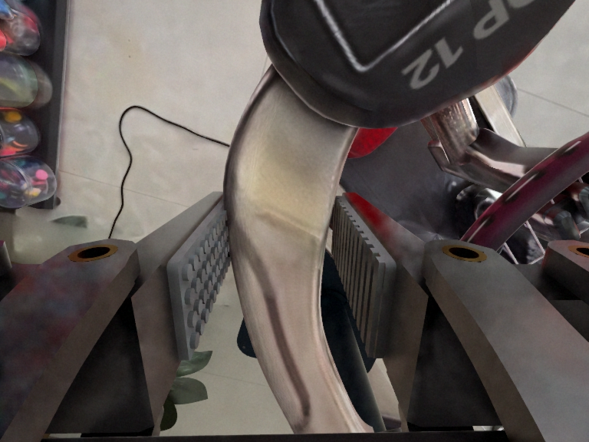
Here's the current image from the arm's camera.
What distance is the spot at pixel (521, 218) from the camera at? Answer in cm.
7.2 centimetres

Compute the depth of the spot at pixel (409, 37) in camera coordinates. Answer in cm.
7.3 centimetres

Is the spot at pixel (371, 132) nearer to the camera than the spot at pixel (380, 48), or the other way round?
the spot at pixel (380, 48)

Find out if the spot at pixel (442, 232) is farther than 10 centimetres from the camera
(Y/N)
Y

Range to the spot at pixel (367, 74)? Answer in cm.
7.6 centimetres

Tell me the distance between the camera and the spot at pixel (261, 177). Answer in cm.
8.9 centimetres

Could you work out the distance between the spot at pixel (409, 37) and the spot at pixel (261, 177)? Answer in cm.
5.3 centimetres

